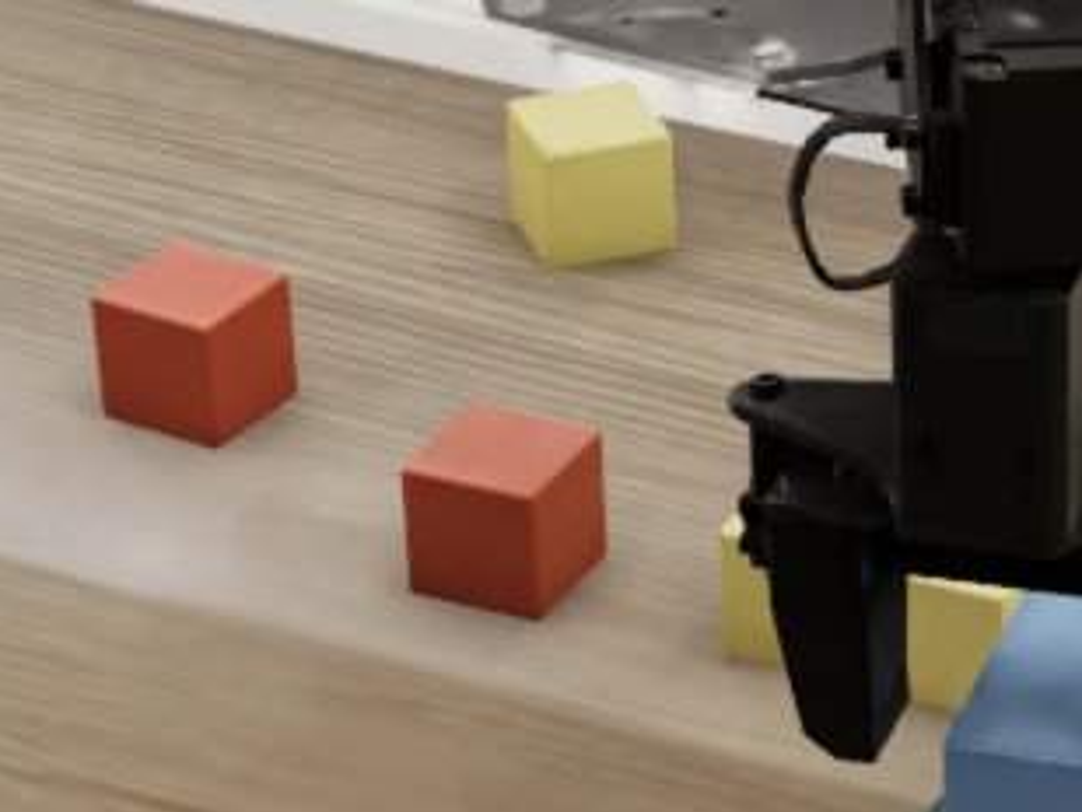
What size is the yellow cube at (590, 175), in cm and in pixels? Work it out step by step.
True size ≈ 3.8 cm
Edge pixels: (577, 91), (605, 261)
Size in pixels = √((605 - 577)² + (261 - 91)²) = 172 px
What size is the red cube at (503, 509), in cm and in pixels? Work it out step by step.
True size ≈ 4.0 cm
Edge pixels: (482, 608), (525, 413)
Size in pixels = √((525 - 482)² + (608 - 413)²) = 200 px
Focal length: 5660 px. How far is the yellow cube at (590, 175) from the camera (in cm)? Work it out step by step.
Distance = focal length · true size / size in pixels = 5660 · 3.8 / 172 = 125.0 cm
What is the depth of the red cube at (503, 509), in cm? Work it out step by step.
Distance = focal length · true size / size in pixels = 5660 · 4.0 / 200 = 113.2 cm
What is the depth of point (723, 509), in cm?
112.6
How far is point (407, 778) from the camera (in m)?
1.046
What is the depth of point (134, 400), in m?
1.153
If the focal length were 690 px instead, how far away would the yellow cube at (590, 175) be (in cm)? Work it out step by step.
Distance = focal length · true size / size in pixels = 690 · 3.8 / 172 = 15.2 cm
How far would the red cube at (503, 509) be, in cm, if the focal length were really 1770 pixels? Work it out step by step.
Distance = focal length · true size / size in pixels = 1770 · 4.0 / 200 = 35.4 cm
